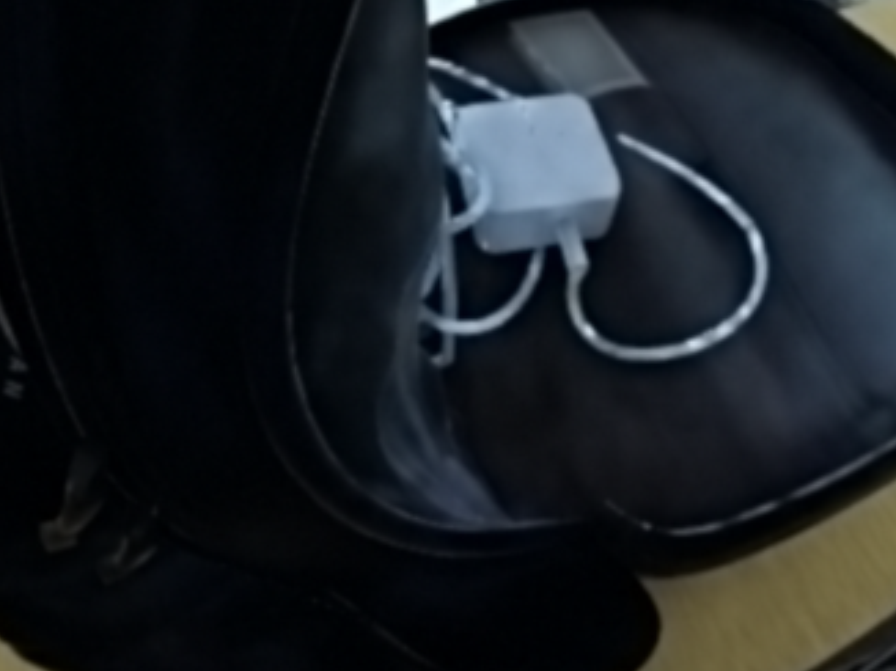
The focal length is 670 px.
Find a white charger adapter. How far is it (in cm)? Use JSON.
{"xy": [542, 177], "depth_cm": 24.2}
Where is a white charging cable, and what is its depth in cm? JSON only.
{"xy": [438, 254], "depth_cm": 20.8}
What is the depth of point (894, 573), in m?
0.235
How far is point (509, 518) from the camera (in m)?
0.216
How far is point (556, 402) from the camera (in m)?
0.235
